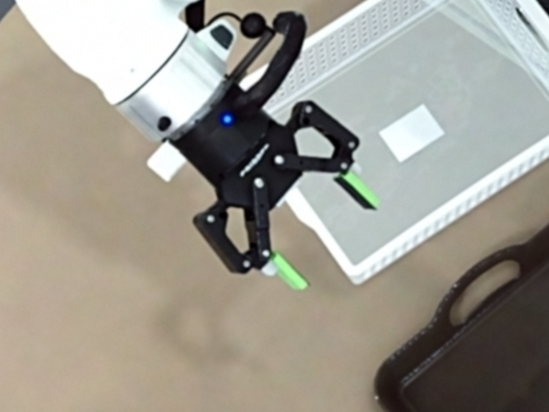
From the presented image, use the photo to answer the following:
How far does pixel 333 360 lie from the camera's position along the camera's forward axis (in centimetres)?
242.9

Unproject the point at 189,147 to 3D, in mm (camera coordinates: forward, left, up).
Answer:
(2140, 69, 48)

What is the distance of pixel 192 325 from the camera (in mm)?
2446

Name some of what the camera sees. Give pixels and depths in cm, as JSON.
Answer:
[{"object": "white plastic basket", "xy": [457, 81], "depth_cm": 251.2}]

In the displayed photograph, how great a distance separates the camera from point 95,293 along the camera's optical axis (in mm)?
2461

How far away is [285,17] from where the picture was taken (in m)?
2.15

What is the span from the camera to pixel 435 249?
2460 mm

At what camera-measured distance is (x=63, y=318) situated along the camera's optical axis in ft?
8.05

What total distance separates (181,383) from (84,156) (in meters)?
0.24

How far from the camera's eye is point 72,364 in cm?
243.9

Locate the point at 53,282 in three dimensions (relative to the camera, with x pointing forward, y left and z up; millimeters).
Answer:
(2466, 205, -71)

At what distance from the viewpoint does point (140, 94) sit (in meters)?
2.11
